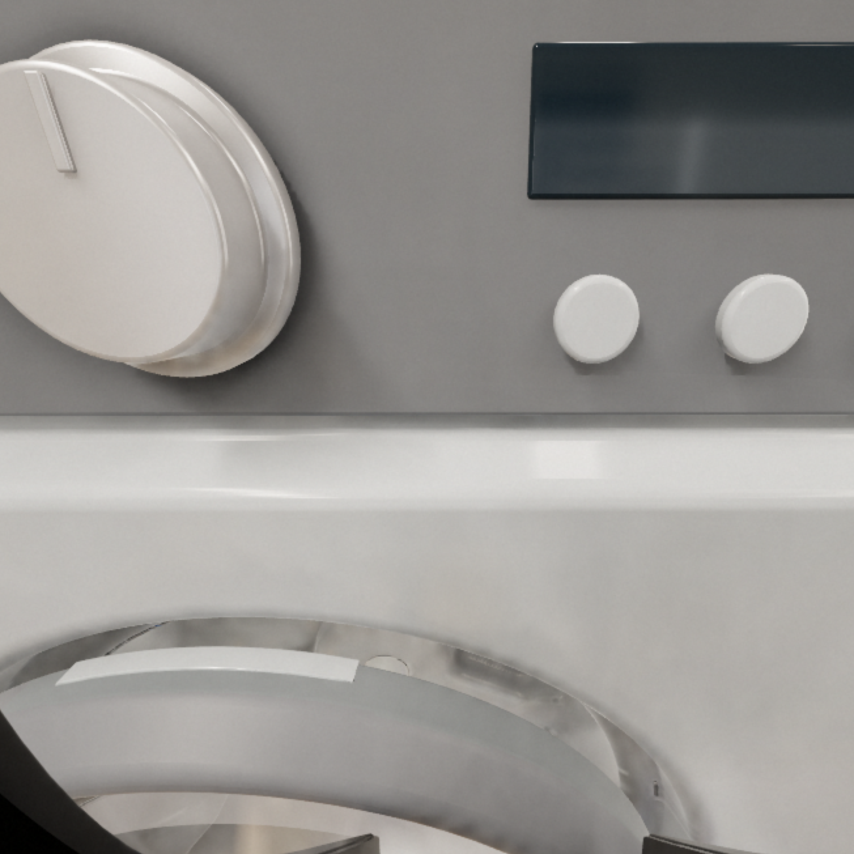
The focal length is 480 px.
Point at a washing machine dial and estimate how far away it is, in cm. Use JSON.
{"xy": [170, 242], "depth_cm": 7.1}
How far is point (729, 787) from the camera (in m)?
0.140
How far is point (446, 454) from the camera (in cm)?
10.4
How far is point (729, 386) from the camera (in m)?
0.100
